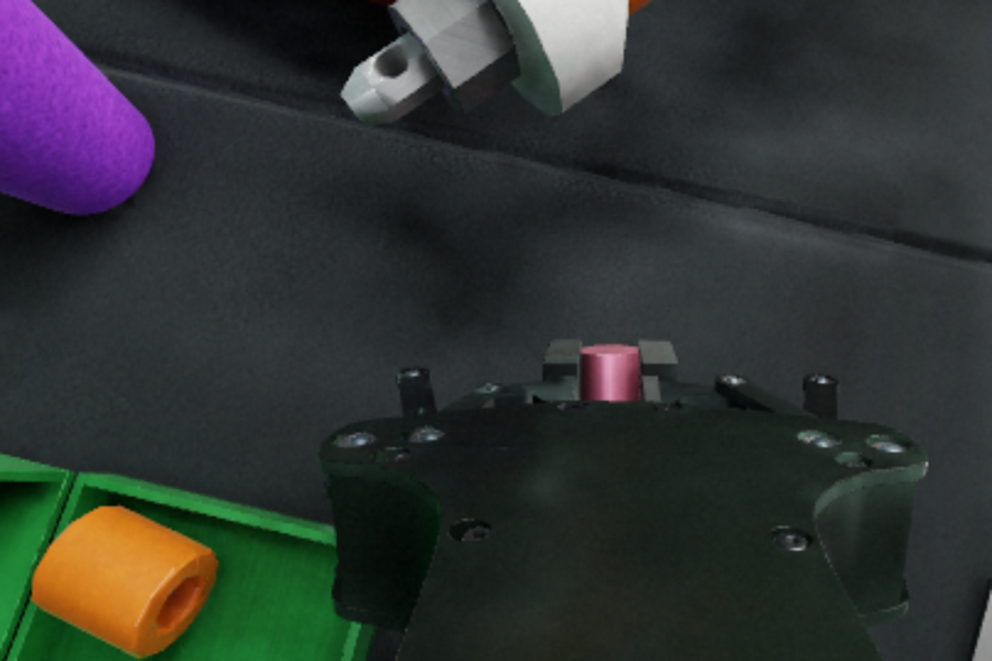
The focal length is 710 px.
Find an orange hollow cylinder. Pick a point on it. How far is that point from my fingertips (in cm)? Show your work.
Where the fingertips would meet: at (609, 375), depth ≈ 17.6 cm
Orange hollow cylinder: at (153, 581), depth ≈ 18.8 cm
Forward = object depth − fingertip depth = 18.8 − 17.6 = 1.2 cm
Right of the fingertips ≈ -12.1 cm
Down from the fingertips ≈ 5.6 cm
Distance = √(forward² + right² + down²) = √(1.2² + (-12.1)² + 5.6²) = 13.4 cm
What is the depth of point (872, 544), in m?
0.101
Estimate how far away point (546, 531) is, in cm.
8.1
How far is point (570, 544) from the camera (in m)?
0.079
